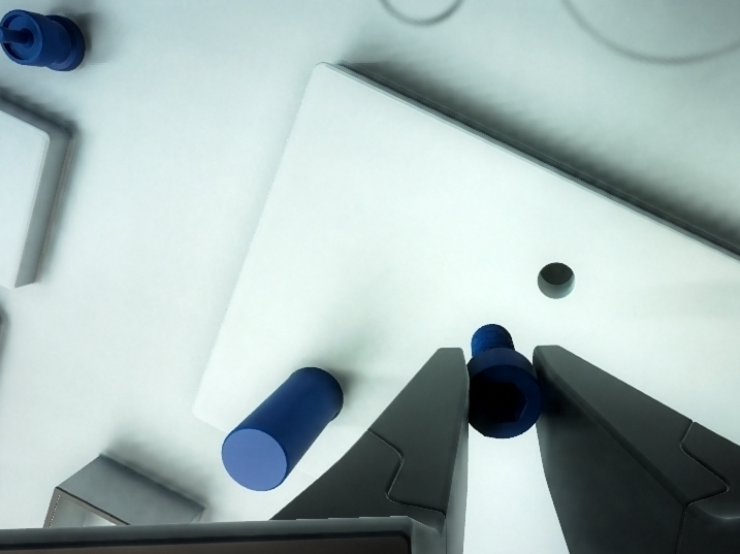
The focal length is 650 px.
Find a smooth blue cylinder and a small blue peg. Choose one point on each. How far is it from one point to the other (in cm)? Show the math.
Smooth blue cylinder: at (278, 420), depth ≈ 14.7 cm
Small blue peg: at (25, 39), depth ≈ 16.4 cm
Difference across the image ≈ 11.5 cm
Depth difference = 16.4 - 14.7 = 1.7 cm
Straight-line distance = √(difference across the image² + depth difference²) = √(11.5² + 1.7²) = 11.6 cm
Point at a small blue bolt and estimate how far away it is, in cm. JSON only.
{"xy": [503, 400], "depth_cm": 10.5}
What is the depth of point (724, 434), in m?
0.161
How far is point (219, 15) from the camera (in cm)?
17.0
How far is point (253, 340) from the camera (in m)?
0.177
